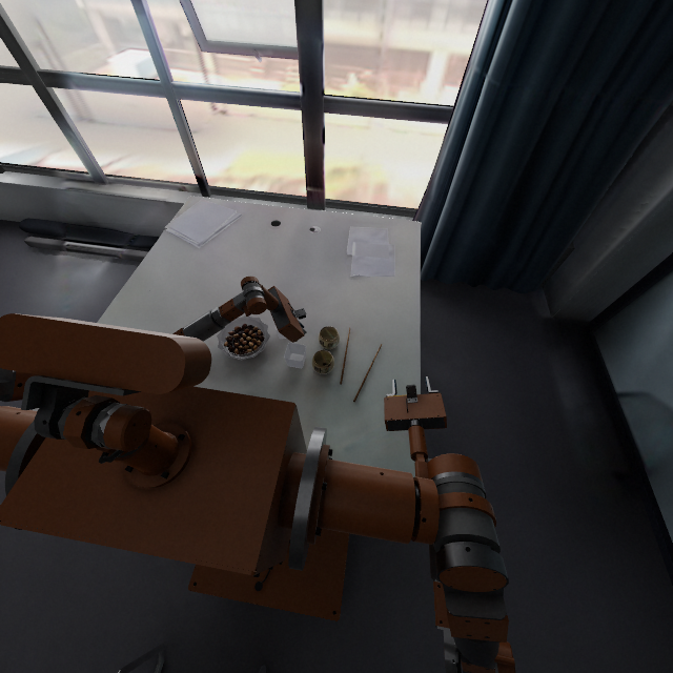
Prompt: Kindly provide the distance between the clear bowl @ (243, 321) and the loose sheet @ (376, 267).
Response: 62.0 centimetres

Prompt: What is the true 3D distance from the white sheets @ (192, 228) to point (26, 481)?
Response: 137.2 centimetres

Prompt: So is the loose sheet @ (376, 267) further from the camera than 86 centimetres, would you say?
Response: Yes

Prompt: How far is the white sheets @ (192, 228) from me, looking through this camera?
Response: 146.7 centimetres

